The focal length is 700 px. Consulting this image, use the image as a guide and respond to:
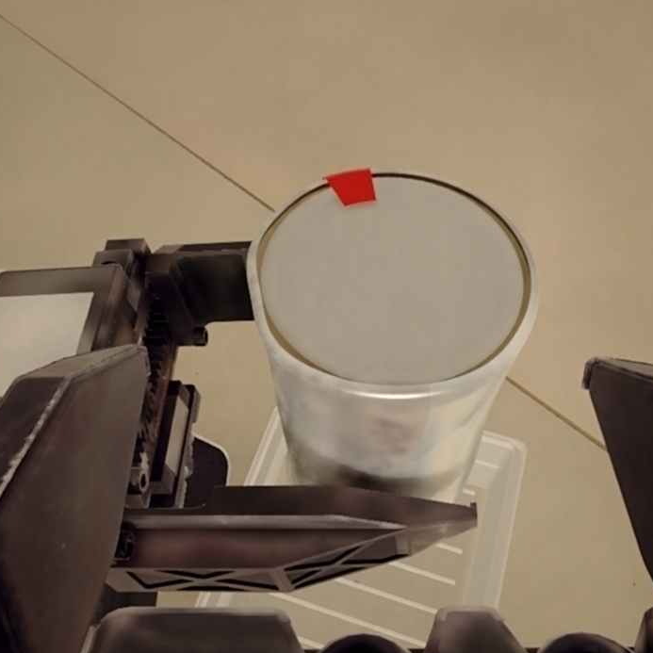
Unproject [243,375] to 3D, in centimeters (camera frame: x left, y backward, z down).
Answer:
(3.9, -33.6, 2.3)

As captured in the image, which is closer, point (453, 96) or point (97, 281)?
point (97, 281)

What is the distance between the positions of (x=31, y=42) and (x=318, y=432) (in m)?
0.45

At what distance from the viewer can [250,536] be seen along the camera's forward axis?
137 millimetres

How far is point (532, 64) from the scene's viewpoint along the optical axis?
0.45 metres

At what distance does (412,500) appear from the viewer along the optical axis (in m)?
0.14

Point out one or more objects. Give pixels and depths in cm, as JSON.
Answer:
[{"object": "cylindrical container", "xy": [358, 276], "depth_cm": 12.5}]

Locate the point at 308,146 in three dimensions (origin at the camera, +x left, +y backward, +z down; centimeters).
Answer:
(1.1, -41.4, -10.6)

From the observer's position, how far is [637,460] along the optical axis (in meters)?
0.10

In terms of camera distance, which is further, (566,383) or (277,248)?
(566,383)

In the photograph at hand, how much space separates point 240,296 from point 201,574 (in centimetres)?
7.2

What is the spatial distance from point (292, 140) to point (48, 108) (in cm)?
15.8

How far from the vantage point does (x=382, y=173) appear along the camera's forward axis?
0.462 feet

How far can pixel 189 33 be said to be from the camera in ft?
1.56

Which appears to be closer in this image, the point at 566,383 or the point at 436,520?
the point at 436,520

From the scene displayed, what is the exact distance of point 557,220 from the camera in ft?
1.24

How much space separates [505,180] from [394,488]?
0.29 metres

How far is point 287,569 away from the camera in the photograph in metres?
0.14
